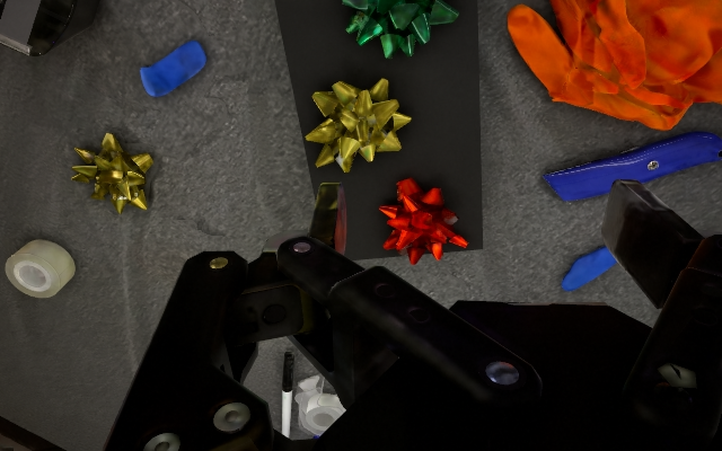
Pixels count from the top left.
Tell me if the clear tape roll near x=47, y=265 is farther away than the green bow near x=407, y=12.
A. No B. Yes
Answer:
B
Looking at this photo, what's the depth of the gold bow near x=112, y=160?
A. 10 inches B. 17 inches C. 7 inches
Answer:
B
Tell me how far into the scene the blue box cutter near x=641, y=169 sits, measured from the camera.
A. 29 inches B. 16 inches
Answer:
B
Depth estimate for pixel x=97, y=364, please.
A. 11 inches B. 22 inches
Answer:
B
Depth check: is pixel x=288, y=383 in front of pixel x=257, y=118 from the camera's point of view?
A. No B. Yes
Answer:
A
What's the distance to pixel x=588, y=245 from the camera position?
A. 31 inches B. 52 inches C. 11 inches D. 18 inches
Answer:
D
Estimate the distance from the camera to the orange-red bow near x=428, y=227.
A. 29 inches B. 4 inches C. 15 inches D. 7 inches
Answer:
C
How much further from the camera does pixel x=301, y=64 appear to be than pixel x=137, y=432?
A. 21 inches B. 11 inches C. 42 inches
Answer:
B
